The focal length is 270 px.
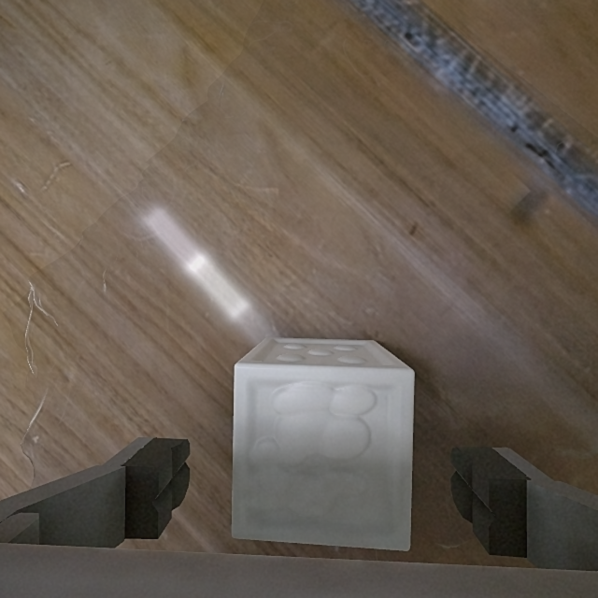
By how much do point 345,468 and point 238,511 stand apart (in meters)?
0.035

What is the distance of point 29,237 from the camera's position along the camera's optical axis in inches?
5.72

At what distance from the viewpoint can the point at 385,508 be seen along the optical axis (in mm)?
82

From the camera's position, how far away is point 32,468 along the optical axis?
14.7 cm

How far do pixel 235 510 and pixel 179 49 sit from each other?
0.667 ft

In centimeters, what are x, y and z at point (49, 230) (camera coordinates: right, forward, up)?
(-13.1, 14.5, 3.6)

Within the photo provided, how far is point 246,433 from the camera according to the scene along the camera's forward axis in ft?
0.270

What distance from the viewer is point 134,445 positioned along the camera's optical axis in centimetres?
7.7

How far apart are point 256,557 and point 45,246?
7.07 inches

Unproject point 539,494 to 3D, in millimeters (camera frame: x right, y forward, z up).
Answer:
(53, 61, -43)

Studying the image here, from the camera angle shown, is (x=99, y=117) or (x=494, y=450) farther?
(x=99, y=117)

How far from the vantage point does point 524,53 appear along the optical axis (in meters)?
0.130

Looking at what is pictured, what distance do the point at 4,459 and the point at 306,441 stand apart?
0.588ft

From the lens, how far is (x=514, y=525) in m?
0.063

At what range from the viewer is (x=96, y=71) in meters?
0.142

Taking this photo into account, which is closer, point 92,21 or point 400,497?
point 400,497

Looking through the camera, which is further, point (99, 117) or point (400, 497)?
point (99, 117)
